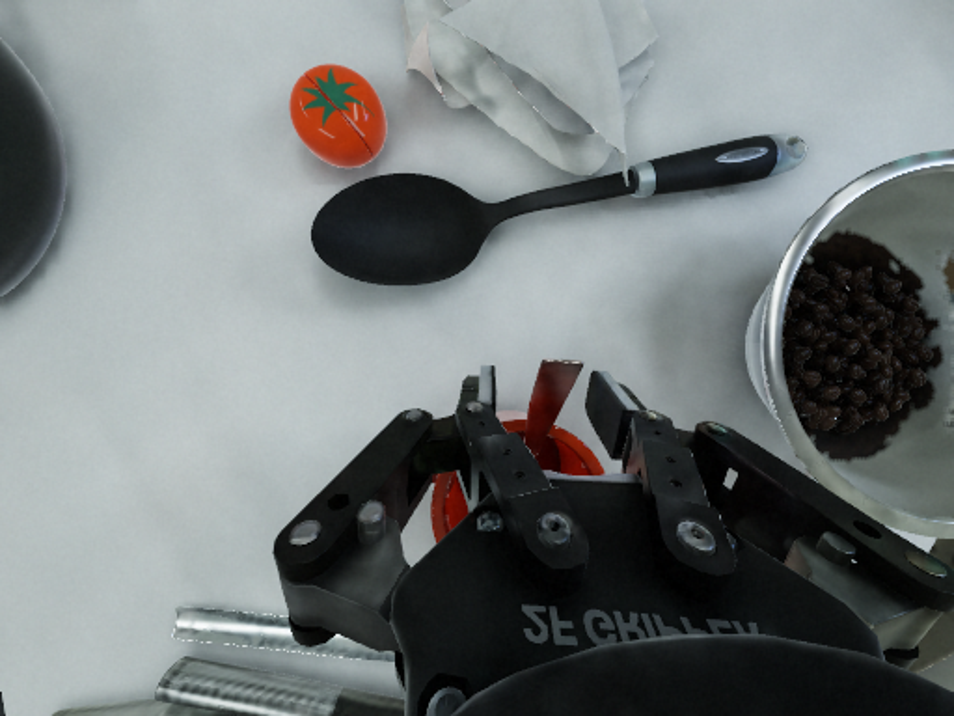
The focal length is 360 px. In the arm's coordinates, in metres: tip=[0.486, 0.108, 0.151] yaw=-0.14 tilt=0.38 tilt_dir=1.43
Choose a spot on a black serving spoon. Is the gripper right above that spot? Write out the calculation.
Black serving spoon: at (429, 232)
Spot straight below the gripper: (517, 374)
Gap right in the image ≈ -0.068 m
Gap up in the image ≈ 0.100 m
Image right, in the arm's axes = (cos(yaw), sin(yaw)) = (cos(-0.14), sin(-0.14)) = (0.990, -0.140)
Image up, in the arm's axes = (-sin(yaw), cos(yaw)) = (0.140, 0.990)
Move = gap right × image right + gap up × image up = -0.068 × (0.990, -0.140) + 0.100 × (0.140, 0.990) = (-0.053, 0.109) m
Target = tip + move = (0.486, 0.108) + (-0.053, 0.109) = (0.433, 0.217) m
Distance to move = √((-0.053)² + 0.109²) = 0.121 m
Lined up (within 0.02 m)? 0.121 ≥ 0.02, so no
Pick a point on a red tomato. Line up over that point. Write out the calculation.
Red tomato: at (327, 114)
Spot straight below the gripper: (517, 374)
Gap right in the image ≈ -0.128 m
Gap up in the image ≈ 0.156 m
Image right, in the arm's axes = (cos(yaw), sin(yaw)) = (cos(-0.14), sin(-0.14)) = (0.990, -0.140)
Image up, in the arm's axes = (-sin(yaw), cos(yaw)) = (0.140, 0.990)
Move = gap right × image right + gap up × image up = -0.128 × (0.990, -0.140) + 0.156 × (0.140, 0.990) = (-0.105, 0.172) m
Target = tip + move = (0.486, 0.108) + (-0.105, 0.172) = (0.381, 0.280) m
Distance to move = √((-0.105)² + 0.172²) = 0.202 m
Lined up already (within 0.02 m)? 0.202 ≥ 0.02, so no
